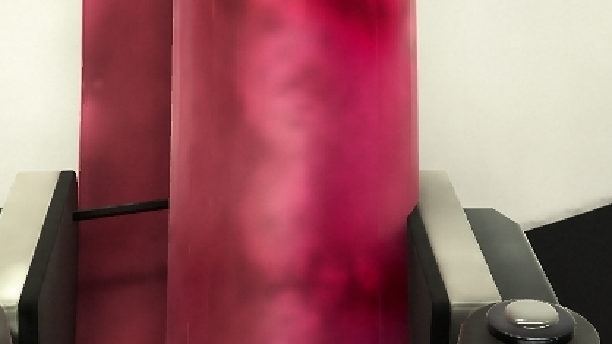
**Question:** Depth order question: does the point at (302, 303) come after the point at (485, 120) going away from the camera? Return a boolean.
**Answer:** false

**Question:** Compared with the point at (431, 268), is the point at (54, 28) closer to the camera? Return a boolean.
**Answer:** false

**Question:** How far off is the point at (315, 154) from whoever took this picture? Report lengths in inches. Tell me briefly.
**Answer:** 5.9 inches.

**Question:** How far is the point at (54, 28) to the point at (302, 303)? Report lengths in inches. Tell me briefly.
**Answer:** Somewhere around 3.7 inches.

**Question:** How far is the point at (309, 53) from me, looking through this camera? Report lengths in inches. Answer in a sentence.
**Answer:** I'd say 6.0 inches.

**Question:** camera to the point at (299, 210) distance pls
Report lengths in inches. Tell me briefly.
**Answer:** Around 5.9 inches.

